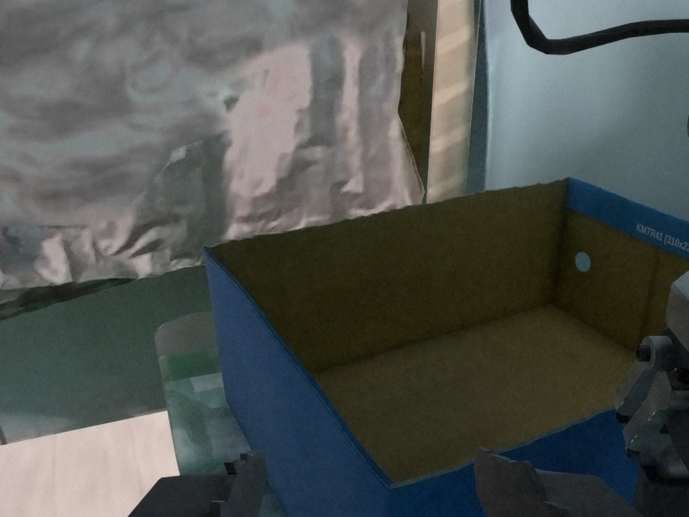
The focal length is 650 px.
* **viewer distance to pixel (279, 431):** 13.3 inches
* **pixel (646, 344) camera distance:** 7.7 inches
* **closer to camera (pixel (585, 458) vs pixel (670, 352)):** pixel (670, 352)
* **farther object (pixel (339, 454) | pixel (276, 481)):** pixel (276, 481)
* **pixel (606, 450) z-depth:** 10.8 inches
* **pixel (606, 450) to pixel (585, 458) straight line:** 0.5 inches
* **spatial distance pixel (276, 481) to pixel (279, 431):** 1.8 inches
